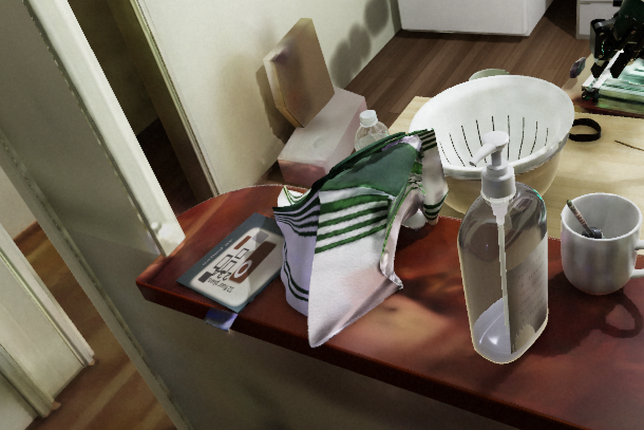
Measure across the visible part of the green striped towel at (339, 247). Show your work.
True size ≈ 24.7 cm
Edge pixels: (281, 276), (446, 196)
Size in pixels = √((446 - 281)² + (276 - 196)²) = 183 px
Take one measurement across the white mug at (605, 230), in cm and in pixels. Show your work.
True size ≈ 10.8 cm
Edge pixels: (591, 193), (626, 282)
Size in pixels = √((626 - 591)² + (282 - 193)²) = 96 px
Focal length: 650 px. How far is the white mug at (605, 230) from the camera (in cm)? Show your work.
Depth = focal length · true size / size in pixels = 650 · 10.8 / 96 = 73.1 cm
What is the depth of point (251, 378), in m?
1.138
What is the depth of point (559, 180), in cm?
117.3
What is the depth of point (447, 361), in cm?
73.8
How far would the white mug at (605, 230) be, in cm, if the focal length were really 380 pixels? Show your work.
Depth = focal length · true size / size in pixels = 380 · 10.8 / 96 = 42.8 cm
